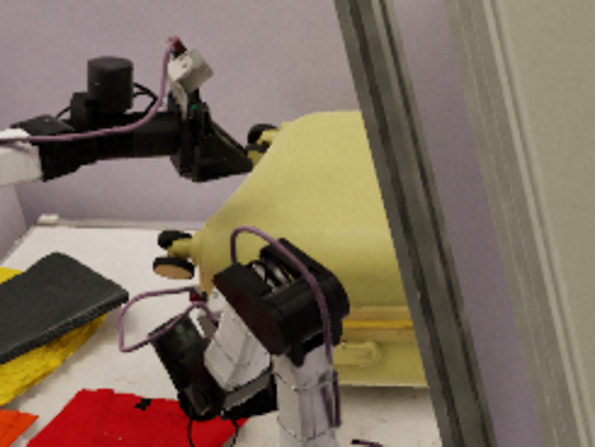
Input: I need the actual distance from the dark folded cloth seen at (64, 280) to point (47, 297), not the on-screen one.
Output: around 5cm
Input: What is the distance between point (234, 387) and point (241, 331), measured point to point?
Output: around 11cm
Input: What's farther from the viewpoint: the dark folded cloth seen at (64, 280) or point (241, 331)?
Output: the dark folded cloth seen at (64, 280)
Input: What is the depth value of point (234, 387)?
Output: around 357cm
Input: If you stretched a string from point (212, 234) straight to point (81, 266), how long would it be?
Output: around 45cm
